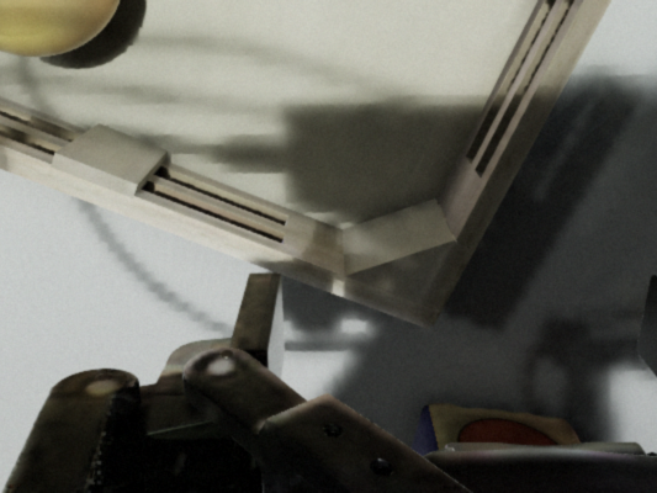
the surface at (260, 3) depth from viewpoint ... 26.0 cm.
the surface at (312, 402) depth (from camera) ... 9.2 cm.
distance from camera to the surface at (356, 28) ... 26.3 cm.
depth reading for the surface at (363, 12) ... 26.1 cm.
